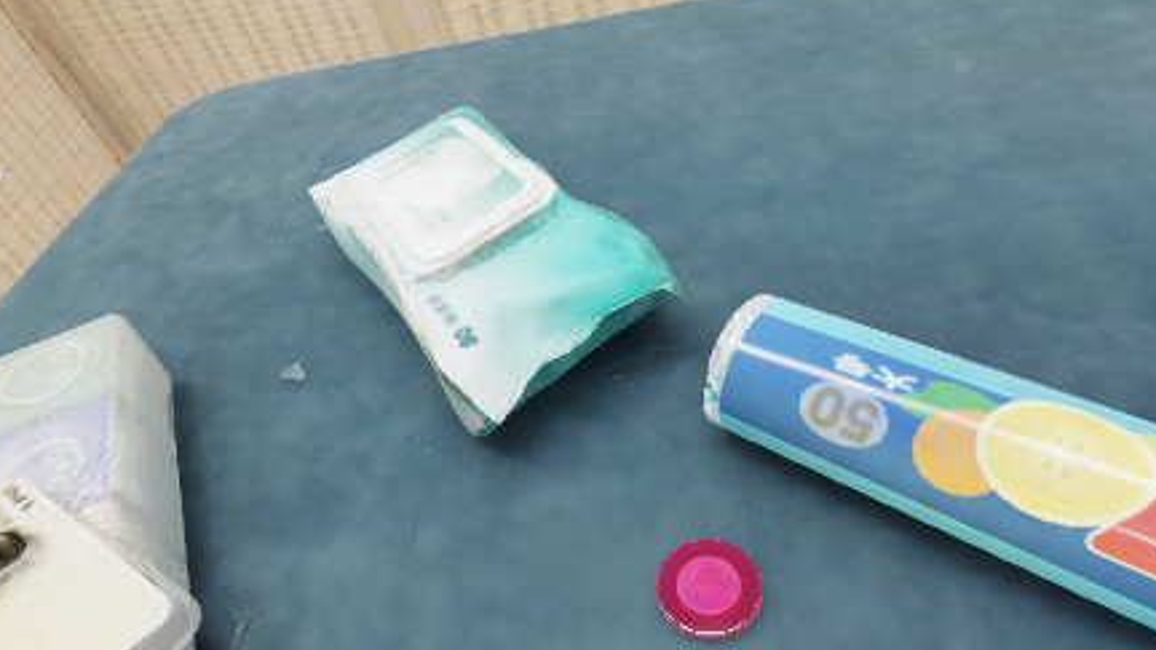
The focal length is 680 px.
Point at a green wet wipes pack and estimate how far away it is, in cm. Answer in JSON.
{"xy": [429, 220], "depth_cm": 26.0}
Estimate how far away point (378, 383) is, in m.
0.29
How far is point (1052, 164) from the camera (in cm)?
29.3
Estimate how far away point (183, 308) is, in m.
0.36
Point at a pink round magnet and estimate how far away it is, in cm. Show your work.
Position in the image: (731, 595)
Endpoints: (671, 552), (746, 626)
Size in pixels = √((746 - 671)² + (626 - 552)²) = 105 px
Real size ≈ 3.0 cm
Depth = focal length · real size / size in pixels = 680 · 3.0 / 105 = 19.4 cm
